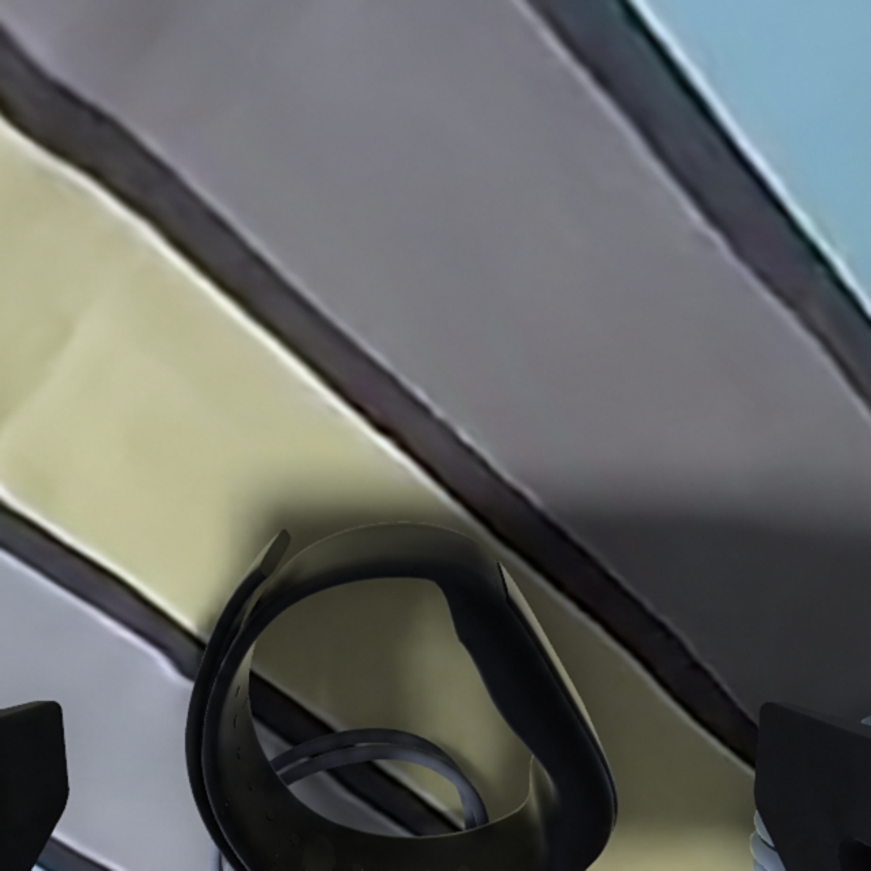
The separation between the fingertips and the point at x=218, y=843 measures 0.034 m.
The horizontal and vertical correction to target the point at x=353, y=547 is 0.008 m to the left and 0.024 m up.
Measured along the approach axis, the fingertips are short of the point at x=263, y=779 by 0.015 m.
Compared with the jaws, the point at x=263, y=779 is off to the left.
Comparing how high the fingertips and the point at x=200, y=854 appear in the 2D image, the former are higher.
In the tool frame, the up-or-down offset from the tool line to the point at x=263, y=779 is 0.016 m down.
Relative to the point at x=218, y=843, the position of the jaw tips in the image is higher.
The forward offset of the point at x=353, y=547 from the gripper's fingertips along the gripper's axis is 0.007 m.
